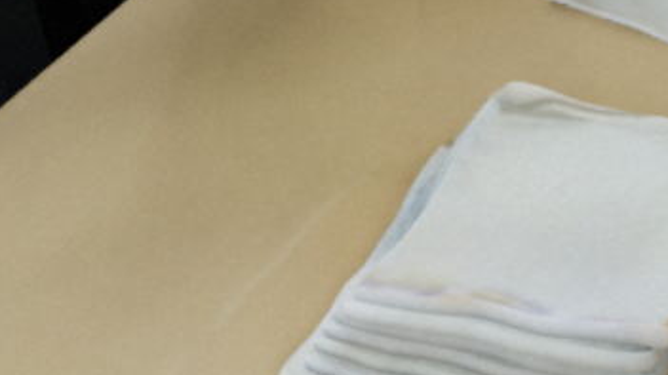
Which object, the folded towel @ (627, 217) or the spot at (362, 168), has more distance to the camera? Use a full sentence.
Ranking the folded towel @ (627, 217) and the spot at (362, 168) by depth, the farther comes out as the spot at (362, 168).
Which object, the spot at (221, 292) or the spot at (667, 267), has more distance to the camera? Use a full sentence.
Ranking the spot at (221, 292) and the spot at (667, 267) by depth, the farther comes out as the spot at (221, 292).
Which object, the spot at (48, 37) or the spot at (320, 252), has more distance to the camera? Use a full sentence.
Ranking the spot at (48, 37) and the spot at (320, 252) by depth, the farther comes out as the spot at (48, 37).
